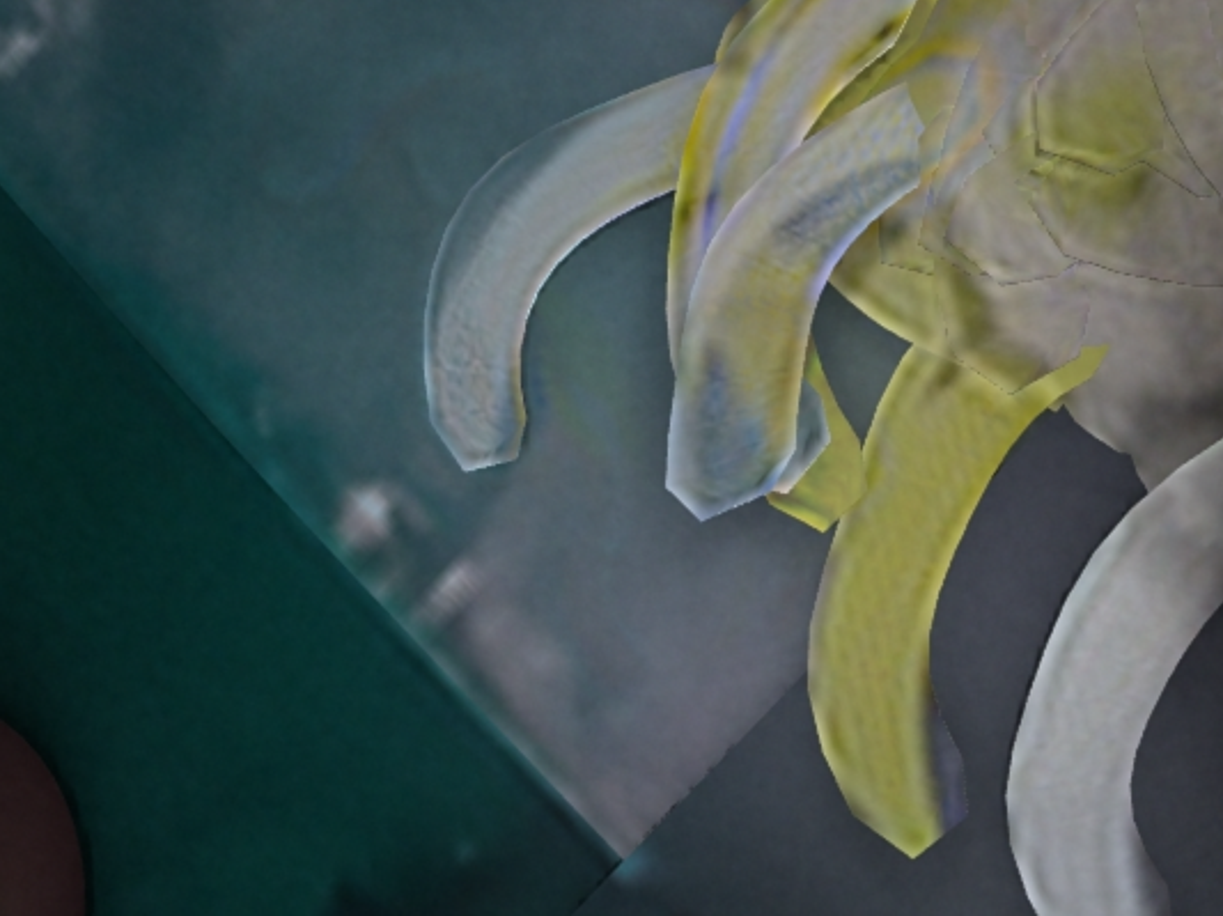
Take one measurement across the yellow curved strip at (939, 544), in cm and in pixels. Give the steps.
Actual size ~ 5.5 cm
Opposite edges: (857, 817), (989, 381)
Apparent size = sqrt((989 - 857)**2 + (817 - 381)**2) = 456 px
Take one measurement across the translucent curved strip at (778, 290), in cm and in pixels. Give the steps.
Actual size ~ 5.6 cm
Opposite edges: (681, 500), (865, 103)
Apparent size = sqrt((865 - 681)**2 + (500 - 103)**2) = 438 px
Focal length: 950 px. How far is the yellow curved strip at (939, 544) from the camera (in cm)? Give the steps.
Depth = focal length * actual size / apparent size = 950 * 5.5 / 456 = 11.5 cm
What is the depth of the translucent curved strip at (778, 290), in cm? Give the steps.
Depth = focal length * actual size / apparent size = 950 * 5.6 / 438 = 12.1 cm
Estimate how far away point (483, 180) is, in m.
0.136
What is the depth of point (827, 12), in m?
0.122
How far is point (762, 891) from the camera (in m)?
0.118
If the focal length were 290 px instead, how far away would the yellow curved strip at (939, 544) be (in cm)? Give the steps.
Depth = focal length * actual size / apparent size = 290 * 5.5 / 456 = 3.5 cm
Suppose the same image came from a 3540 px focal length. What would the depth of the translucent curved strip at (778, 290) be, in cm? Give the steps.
Depth = focal length * actual size / apparent size = 3540 * 5.6 / 438 = 45.3 cm
